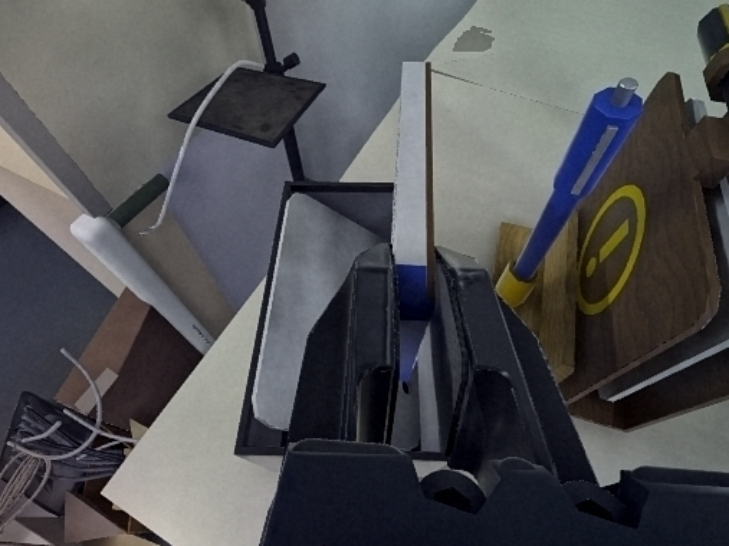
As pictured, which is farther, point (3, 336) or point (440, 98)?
point (3, 336)

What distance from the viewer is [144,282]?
24.56 inches

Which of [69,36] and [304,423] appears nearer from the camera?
[304,423]

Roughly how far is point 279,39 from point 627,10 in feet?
2.419

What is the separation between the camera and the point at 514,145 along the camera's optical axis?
12.50 inches

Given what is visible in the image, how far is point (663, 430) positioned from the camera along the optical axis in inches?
7.99

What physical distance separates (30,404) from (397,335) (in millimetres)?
1048

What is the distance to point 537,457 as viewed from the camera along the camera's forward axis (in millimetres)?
46

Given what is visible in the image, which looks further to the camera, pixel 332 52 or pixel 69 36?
pixel 332 52

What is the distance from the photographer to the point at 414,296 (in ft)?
0.281

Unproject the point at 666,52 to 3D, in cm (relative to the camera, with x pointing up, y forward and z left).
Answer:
(21.8, 38.7, -29.8)

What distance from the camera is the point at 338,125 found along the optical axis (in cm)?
104.3

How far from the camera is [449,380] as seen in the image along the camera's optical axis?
7.0 centimetres

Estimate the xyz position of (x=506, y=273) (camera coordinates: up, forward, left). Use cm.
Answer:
(0.0, 21.6, -7.8)

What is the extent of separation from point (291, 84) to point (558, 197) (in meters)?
0.505

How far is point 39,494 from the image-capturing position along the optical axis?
71.4 cm

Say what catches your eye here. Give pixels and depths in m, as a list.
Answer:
- blue pen [595, 140]: 0.123 m
- bin [378, 217]: 0.225 m

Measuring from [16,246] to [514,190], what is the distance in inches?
60.53
